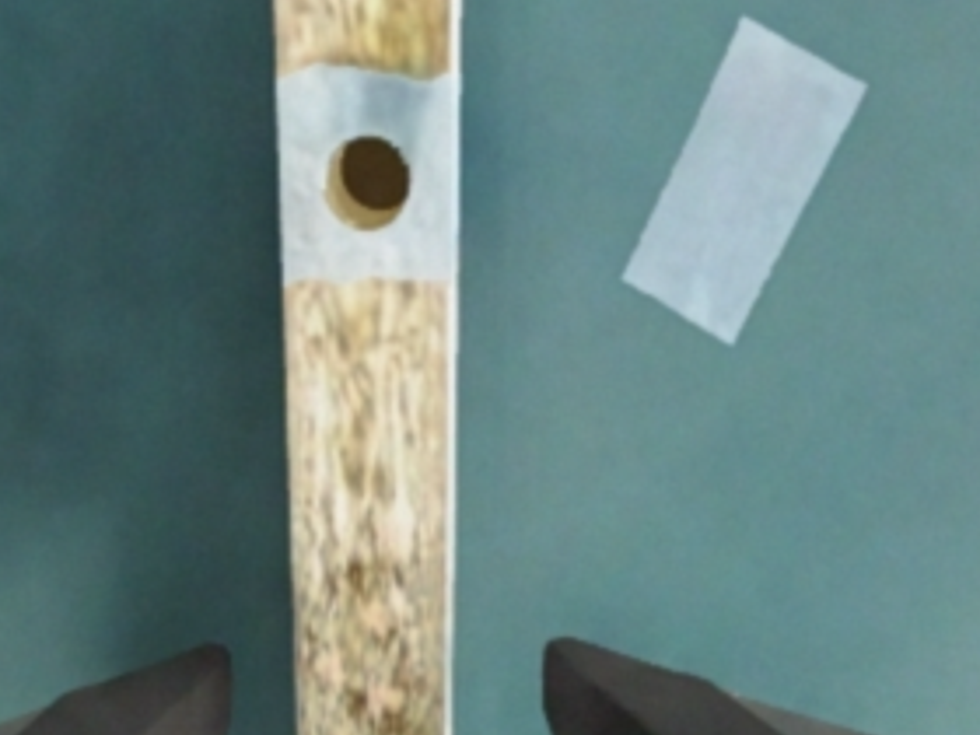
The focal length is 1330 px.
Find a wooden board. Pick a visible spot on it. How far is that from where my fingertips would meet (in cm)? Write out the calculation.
Where the fingertips would meet: pixel (388, 684), depth ≈ 16.3 cm
Wooden board: pixel (348, 243), depth ≈ 12.3 cm
Ahead = object depth - fingertip depth = 12.3 - 16.3 = -4.0 cm
Right of the fingertips ≈ -0.5 cm
Down from the fingertips ≈ -4.5 cm
Total distance = sqrt(ahead^2 + right^2 + down^2) = sqrt((-4.0)^2 + (-0.5)^2 + (-4.5)^2) = 6.0 cm
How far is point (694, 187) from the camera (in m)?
0.17
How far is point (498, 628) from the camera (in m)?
0.19
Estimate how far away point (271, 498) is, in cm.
18.7
